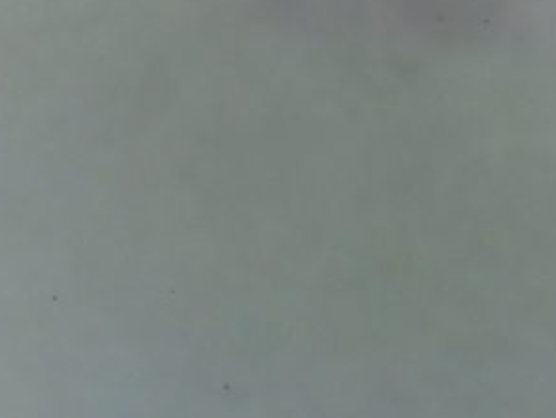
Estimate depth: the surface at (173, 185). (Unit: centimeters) 30.7 cm.
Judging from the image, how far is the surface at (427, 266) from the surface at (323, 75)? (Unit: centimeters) 4.0 cm.
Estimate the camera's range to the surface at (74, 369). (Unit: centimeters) 28.5 cm.
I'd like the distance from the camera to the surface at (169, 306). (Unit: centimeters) 29.2 cm.
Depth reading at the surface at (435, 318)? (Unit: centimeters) 29.0 cm.
